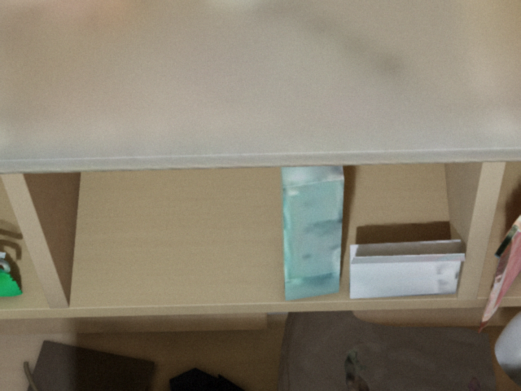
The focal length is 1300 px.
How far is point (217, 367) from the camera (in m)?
1.729
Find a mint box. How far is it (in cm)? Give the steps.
Position in the image: (308, 224)
Opposite edges: (281, 233), (341, 232)
Size in pixels = √((341 - 281)² + (233 - 232)²) = 60 px
Real size ≈ 5.3 cm
Distance = focal length × real size / size in pixels = 1300 × 5.3 / 60 = 114.8 cm
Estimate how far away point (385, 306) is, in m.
1.250
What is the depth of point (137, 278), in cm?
126.3
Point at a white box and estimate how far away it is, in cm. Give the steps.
Position in the image: (370, 264)
Opposite edges: (349, 271), (459, 266)
Size in pixels = √((459 - 349)² + (271 - 266)²) = 110 px
Real size ≈ 10.1 cm
Distance = focal length × real size / size in pixels = 1300 × 10.1 / 110 = 119.4 cm
